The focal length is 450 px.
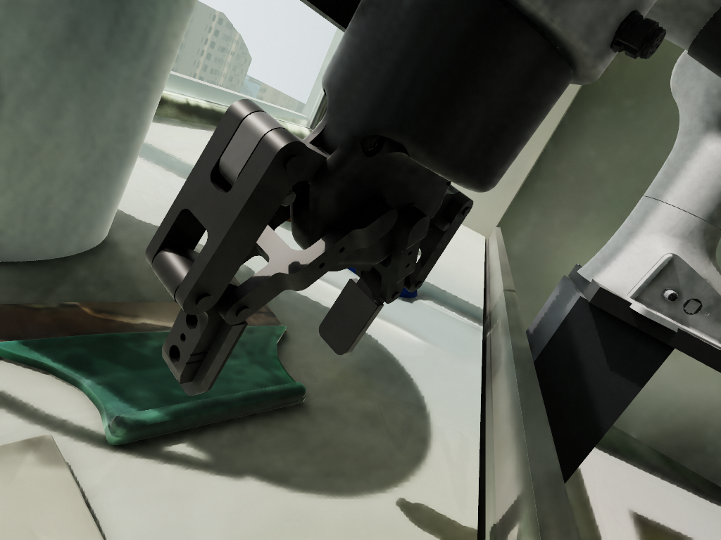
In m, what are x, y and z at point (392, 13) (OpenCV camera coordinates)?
(0.009, -0.074, 0.130)

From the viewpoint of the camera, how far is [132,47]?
28.9 cm

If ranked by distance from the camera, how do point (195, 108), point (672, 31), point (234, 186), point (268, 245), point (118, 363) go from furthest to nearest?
1. point (195, 108)
2. point (118, 363)
3. point (672, 31)
4. point (268, 245)
5. point (234, 186)

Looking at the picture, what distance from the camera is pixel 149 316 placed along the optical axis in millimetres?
324

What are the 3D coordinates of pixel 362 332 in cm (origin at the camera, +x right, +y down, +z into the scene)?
(0.1, 3.3, 23.6)

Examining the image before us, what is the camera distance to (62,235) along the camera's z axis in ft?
1.085

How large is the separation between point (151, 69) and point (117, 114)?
4.0cm

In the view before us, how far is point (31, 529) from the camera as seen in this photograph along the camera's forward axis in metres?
0.165

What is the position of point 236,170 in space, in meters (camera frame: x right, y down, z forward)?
(-0.033, -0.027, 0.120)

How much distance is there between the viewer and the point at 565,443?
0.678m

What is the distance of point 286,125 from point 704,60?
55.64 inches

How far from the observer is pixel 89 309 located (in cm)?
30.1

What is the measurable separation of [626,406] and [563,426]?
0.091m

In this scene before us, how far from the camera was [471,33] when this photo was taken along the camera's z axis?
12.2cm

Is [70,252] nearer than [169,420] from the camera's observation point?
No

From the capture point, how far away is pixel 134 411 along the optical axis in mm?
239

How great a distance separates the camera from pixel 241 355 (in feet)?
1.068

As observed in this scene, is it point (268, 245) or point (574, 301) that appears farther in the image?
point (574, 301)

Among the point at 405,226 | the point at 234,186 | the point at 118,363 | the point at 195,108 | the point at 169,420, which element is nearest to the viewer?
the point at 234,186

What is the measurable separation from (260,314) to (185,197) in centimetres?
27.8

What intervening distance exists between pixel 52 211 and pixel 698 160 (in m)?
0.717

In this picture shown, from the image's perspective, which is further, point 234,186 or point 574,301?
point 574,301

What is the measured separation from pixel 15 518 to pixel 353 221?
0.166 metres
